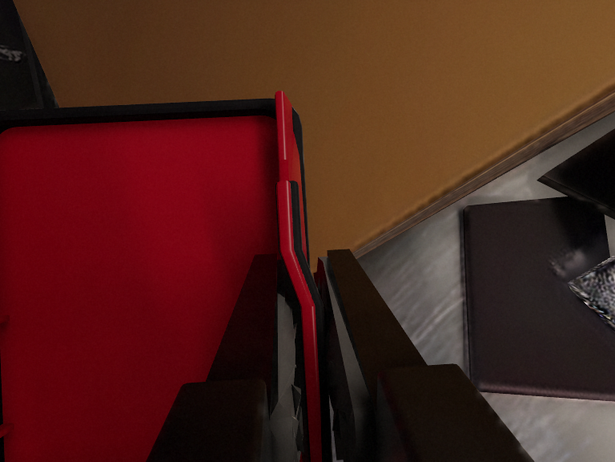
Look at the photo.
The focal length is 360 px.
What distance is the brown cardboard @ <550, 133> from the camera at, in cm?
Roughly 17.5 centimeters.
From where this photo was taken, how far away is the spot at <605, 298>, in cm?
Roughly 17.8 centimeters from the viewpoint.
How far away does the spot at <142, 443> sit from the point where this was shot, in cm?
Maybe 8.3 centimeters.
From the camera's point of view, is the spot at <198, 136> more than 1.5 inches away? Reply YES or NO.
YES.
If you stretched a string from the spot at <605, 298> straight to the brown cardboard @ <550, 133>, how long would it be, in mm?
85 millimeters or so.
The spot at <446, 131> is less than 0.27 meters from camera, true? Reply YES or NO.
YES.
